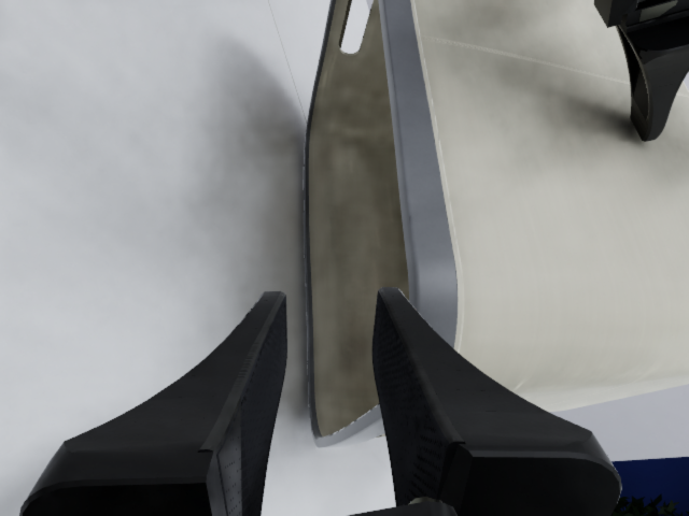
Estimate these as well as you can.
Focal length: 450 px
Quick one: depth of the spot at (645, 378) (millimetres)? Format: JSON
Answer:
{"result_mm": 208}
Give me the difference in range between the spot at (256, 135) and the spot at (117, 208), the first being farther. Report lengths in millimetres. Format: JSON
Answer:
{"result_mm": 161}
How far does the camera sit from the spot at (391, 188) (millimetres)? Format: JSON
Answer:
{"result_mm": 482}
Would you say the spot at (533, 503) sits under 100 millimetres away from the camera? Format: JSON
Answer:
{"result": true}
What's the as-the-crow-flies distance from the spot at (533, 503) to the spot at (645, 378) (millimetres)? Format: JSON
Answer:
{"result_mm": 189}
